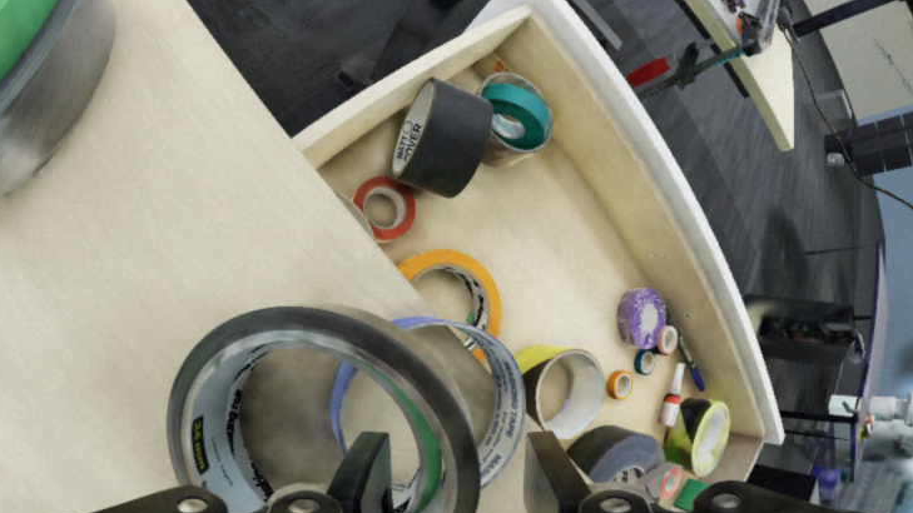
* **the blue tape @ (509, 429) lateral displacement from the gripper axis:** Right: 24 millimeters.
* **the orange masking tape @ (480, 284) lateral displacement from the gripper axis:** Right: 21 millimeters.
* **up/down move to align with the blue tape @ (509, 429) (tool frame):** Down: 21 millimeters.
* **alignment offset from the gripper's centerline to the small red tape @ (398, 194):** Left: 46 millimeters and up: 118 millimeters.
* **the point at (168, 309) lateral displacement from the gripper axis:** Left: 119 millimeters.
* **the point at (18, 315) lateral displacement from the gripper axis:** Left: 194 millimeters.
